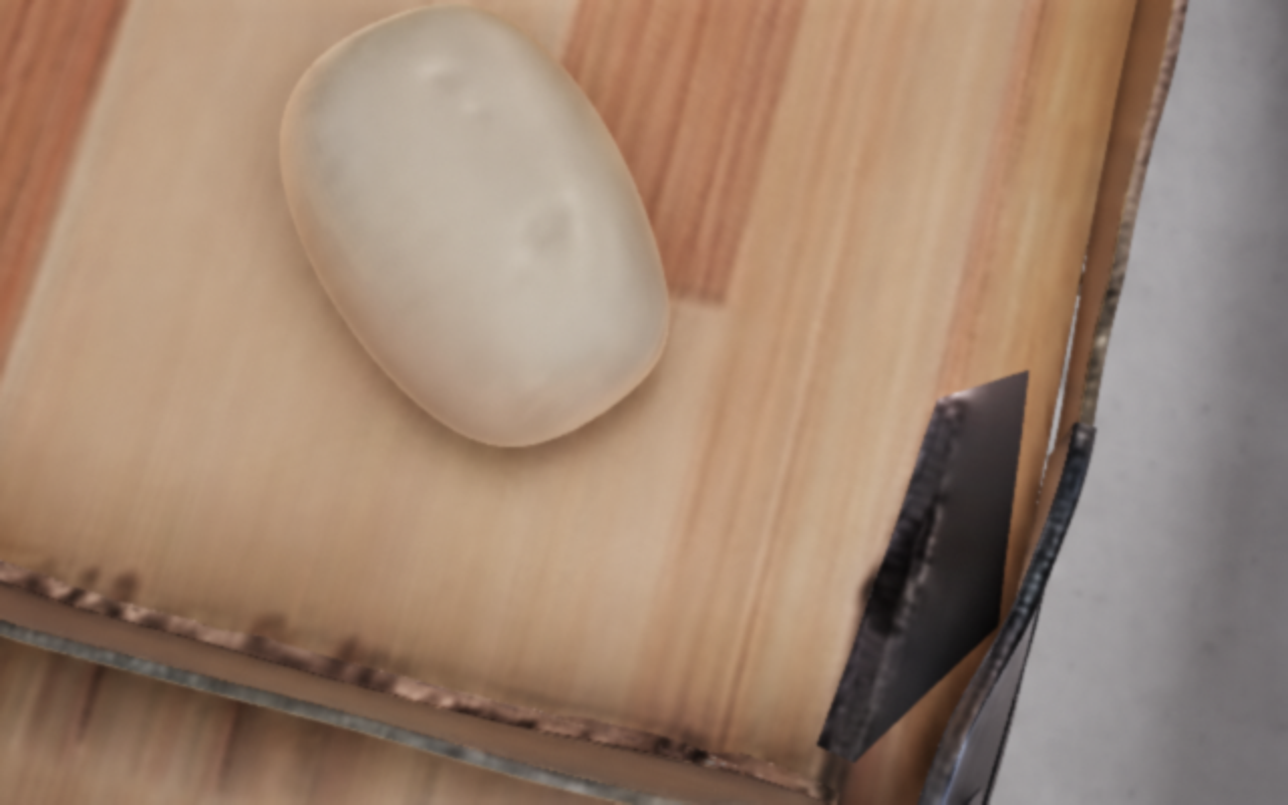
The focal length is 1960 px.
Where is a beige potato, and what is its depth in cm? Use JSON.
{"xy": [425, 228], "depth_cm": 22.1}
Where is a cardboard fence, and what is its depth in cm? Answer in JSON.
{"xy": [465, 739], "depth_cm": 22.7}
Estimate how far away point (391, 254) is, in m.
0.223
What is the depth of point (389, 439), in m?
0.254
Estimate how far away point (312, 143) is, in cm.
22.8
